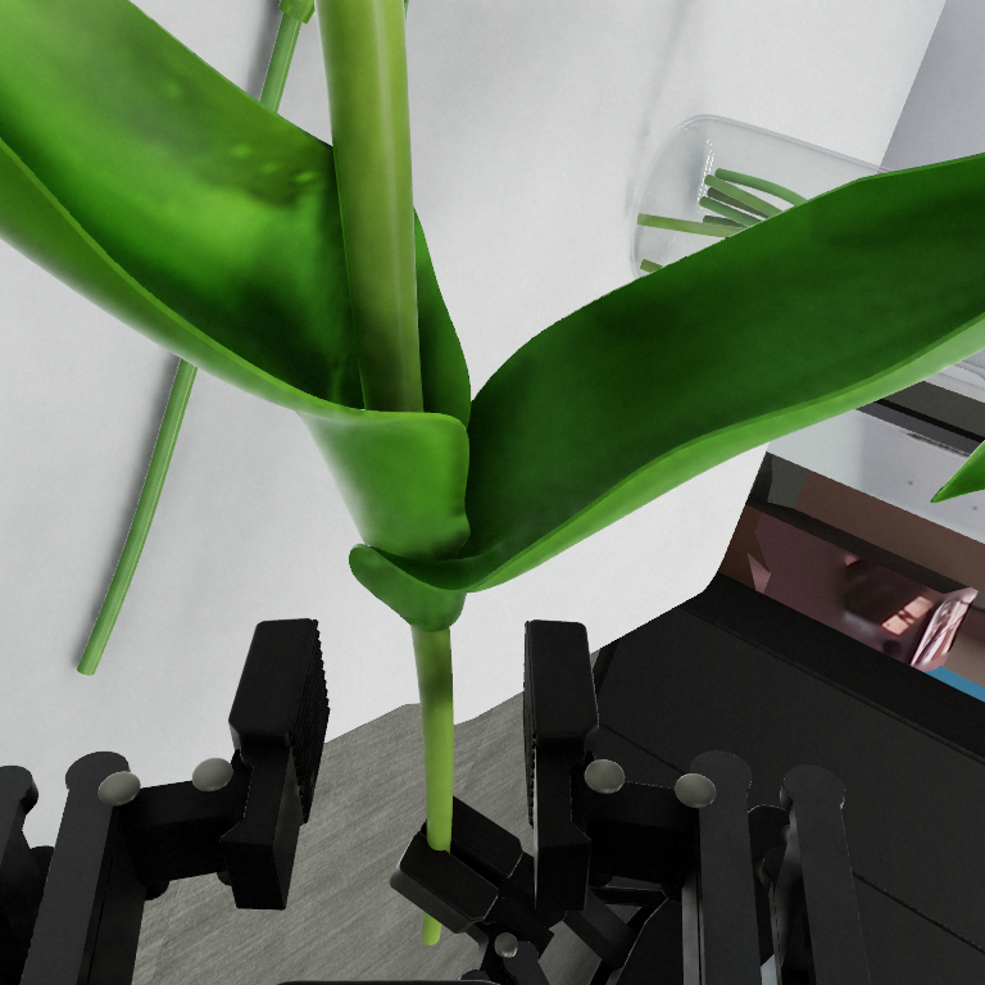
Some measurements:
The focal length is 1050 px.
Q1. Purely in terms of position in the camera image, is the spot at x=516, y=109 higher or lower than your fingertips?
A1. Higher.

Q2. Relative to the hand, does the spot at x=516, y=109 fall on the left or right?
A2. Right.

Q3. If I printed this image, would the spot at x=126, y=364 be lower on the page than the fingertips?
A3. No.

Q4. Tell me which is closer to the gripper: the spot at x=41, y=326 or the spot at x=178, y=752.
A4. The spot at x=41, y=326.

